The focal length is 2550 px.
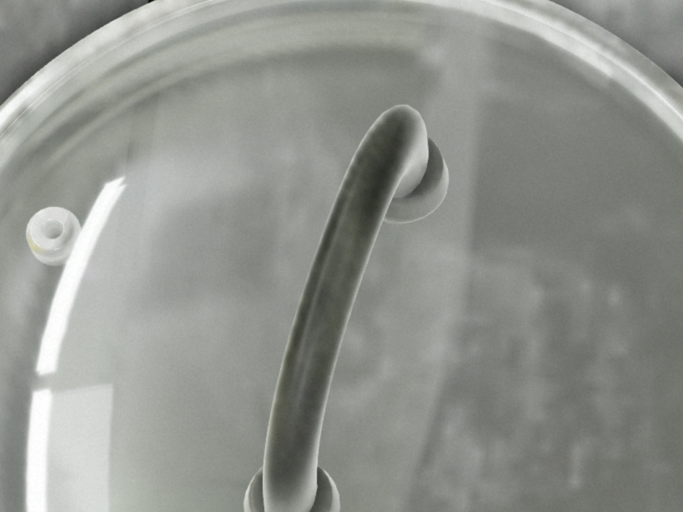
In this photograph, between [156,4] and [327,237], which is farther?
[156,4]

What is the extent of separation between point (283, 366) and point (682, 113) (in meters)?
0.113

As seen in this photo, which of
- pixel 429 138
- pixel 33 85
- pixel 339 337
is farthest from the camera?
pixel 33 85

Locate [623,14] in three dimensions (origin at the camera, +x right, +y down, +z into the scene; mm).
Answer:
(55, -47, 500)

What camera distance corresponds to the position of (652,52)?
0.496 meters

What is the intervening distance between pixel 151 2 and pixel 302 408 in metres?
0.128

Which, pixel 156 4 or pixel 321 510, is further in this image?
pixel 156 4

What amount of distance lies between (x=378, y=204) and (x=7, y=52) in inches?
4.70

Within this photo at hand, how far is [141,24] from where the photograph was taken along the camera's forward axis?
486mm

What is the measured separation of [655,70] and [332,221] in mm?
101

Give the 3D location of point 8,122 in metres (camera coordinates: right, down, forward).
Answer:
(-0.063, -0.025, 0.479)

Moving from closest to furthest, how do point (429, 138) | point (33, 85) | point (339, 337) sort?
point (339, 337) → point (429, 138) → point (33, 85)

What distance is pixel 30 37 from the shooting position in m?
0.501

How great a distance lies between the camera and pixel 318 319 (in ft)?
1.316

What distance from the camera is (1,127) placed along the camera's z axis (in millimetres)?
478

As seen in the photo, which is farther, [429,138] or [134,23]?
[134,23]

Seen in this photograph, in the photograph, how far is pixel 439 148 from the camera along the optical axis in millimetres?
451

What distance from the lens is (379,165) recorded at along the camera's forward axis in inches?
16.19

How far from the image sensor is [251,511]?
1.405 feet

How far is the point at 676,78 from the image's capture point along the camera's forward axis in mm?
494

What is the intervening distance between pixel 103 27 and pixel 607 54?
0.096 metres

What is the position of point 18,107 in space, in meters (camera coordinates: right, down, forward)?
(-0.061, -0.028, 0.480)
